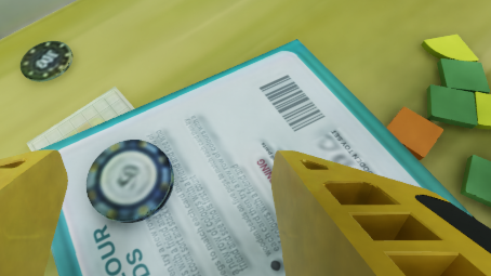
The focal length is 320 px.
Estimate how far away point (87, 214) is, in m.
0.149
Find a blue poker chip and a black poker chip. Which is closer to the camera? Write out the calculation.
Blue poker chip: at (119, 176), depth ≈ 15.1 cm
Black poker chip: at (52, 57), depth ≈ 24.9 cm
Depths: 15.1 < 24.9
Closer to the camera: blue poker chip
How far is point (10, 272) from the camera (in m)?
0.071
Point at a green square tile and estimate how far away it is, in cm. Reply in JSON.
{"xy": [480, 172], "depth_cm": 18.0}
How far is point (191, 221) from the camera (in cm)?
14.5
